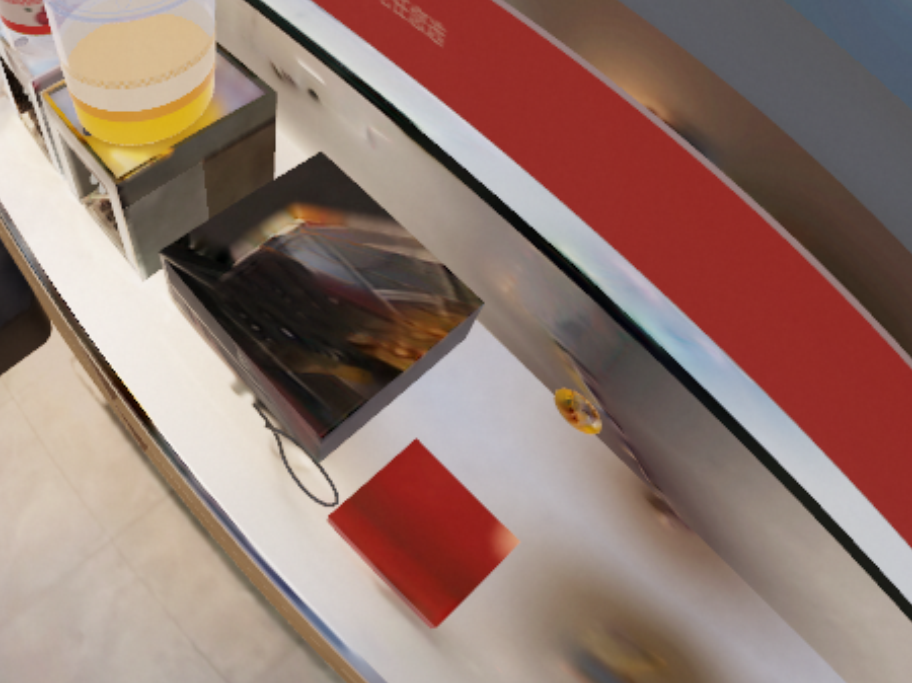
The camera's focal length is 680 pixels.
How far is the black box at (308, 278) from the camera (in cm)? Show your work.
Physical size ≈ 46.8 cm
Edges: (241, 199), (405, 390)
Apparent size = √((405 - 241)² + (390 - 199)²) = 252 px
Distance = focal length × physical size / apparent size = 680 × 46.8 / 252 = 126.3 cm
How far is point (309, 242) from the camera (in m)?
1.231
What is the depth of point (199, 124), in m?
1.182
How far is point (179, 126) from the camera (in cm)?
113.9
